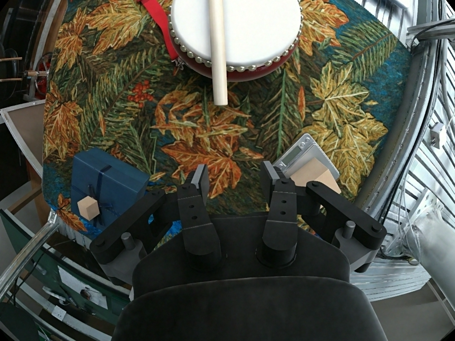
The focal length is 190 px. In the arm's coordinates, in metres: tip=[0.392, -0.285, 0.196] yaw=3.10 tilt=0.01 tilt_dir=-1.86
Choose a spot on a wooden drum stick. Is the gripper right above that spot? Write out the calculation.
Wooden drum stick: pixel (219, 88)
Spot straight below the gripper: (230, 130)
Gap right in the picture ~ -0.009 m
Gap up in the picture ~ 0.072 m
Picture right, in the arm's axes = (cos(yaw), sin(yaw)) = (cos(3.10), sin(3.10)) = (-0.999, 0.042)
Picture up, in the arm's axes = (-sin(yaw), cos(yaw)) = (-0.042, -0.999)
Move = gap right * picture right + gap up * picture up = -0.009 * (-0.999, 0.042) + 0.072 * (-0.042, -0.999) = (0.006, -0.072) m
New position = tip + move = (0.392, -0.285) + (0.006, -0.072) = (0.398, -0.357) m
Length of the move = sqrt(0.006**2 + (-0.072)**2) = 0.072 m
Lined up (within 0.02 m)? 0.072 >= 0.02, so no
